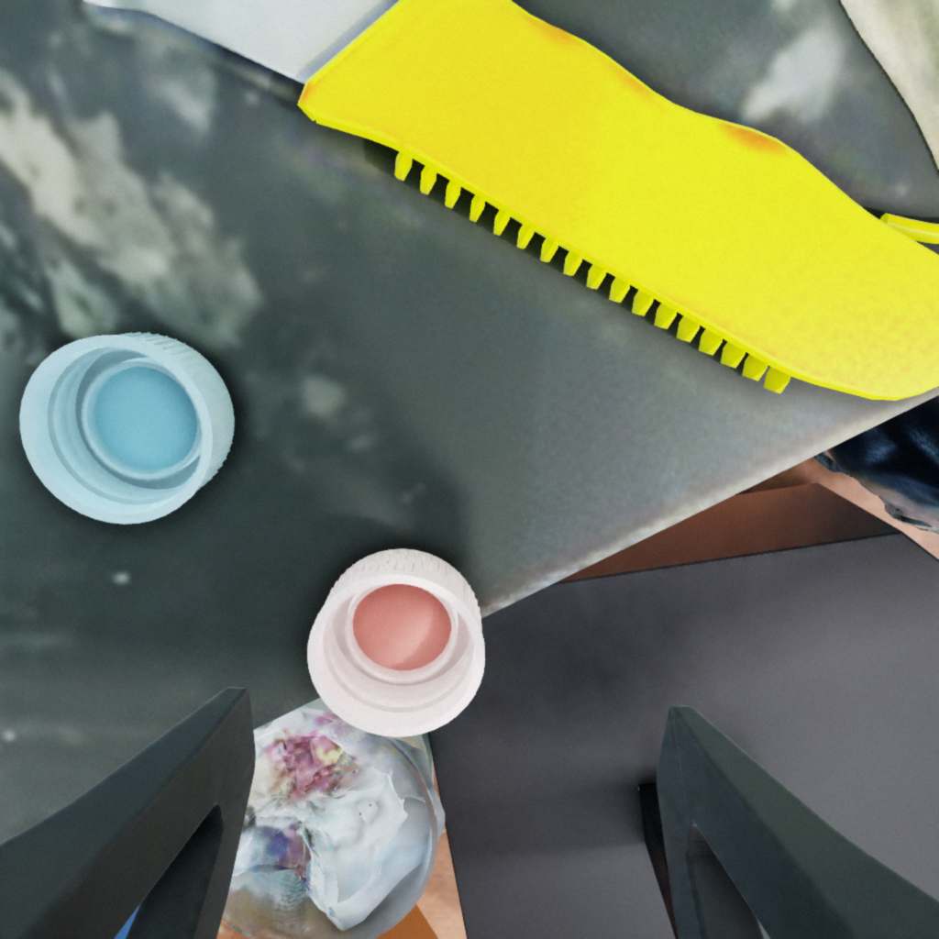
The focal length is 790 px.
Which is closest to the pincers, the spot at (913, 156) or the spot at (725, 336)?
That would be the spot at (725, 336).
need to line up on the small light-blue round container at (159, 401), how much each way
Move the gripper 2.1 inches to the left and 1.2 inches up.
In the wrist image, what vertical offset does the yellow handled utility knife have from the end effector's pointing axis?
Offset is 2.7 inches up.
Need depth of the small light-blue round container at (159, 401) from the camera.
The camera is 5.5 inches from the small light-blue round container at (159, 401).
Check the distance from my fingertips to the spot at (794, 149).
About 4.4 inches from the spot at (794, 149).
Which direction, left or right, aligns the end effector with the yellow handled utility knife?
The yellow handled utility knife? right.
What forward advance puts the fingertips level with the yellow handled utility knife?
2.0 inches more.
